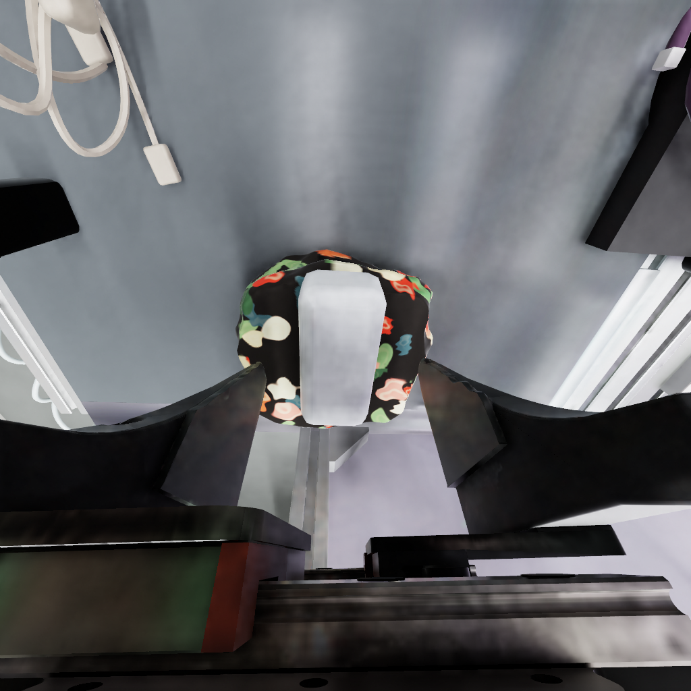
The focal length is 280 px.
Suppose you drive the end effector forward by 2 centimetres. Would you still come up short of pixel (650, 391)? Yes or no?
Yes
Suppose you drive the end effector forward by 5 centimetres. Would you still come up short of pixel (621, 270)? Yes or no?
Yes
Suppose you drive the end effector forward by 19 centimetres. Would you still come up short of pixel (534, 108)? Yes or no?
No
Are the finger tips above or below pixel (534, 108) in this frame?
The finger tips appear below pixel (534, 108) in the frame.
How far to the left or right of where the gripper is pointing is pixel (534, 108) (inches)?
It comes to 4.2 inches to the right.
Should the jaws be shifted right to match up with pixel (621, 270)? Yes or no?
Yes
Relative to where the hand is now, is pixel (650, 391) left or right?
I'm going with right.
